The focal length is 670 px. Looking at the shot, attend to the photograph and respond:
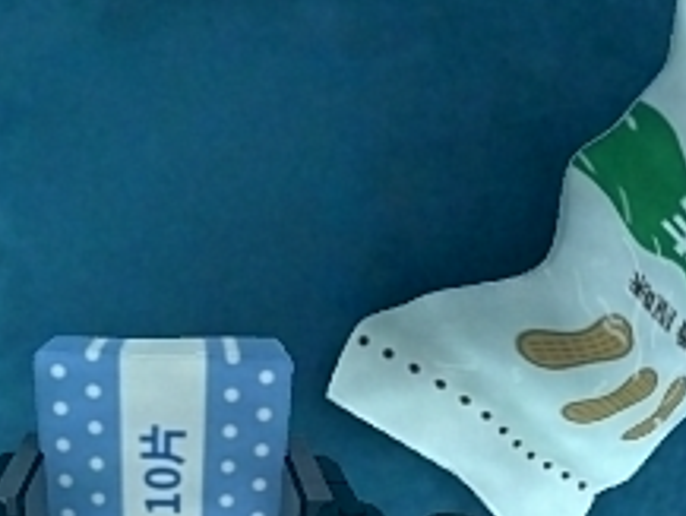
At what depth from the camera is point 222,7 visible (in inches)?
7.30

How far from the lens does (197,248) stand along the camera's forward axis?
0.192 m

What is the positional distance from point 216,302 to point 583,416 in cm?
11.5

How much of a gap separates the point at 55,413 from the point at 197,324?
0.073 meters

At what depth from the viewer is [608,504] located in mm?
238

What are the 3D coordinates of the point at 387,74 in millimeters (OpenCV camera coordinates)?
(14, -55, 198)

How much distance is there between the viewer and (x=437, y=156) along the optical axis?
0.205m

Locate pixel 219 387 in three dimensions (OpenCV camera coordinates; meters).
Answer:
(-0.025, 0.026, 0.131)

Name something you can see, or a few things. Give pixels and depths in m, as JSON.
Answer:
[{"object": "white snack bag", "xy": [665, 302], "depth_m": 0.175}]

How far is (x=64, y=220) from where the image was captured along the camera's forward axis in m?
0.183

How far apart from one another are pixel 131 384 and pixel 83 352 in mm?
12

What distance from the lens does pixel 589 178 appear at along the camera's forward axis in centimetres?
17.6

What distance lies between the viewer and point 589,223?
17.3 centimetres

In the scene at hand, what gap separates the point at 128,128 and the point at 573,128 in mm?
140

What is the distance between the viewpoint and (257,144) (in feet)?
0.632
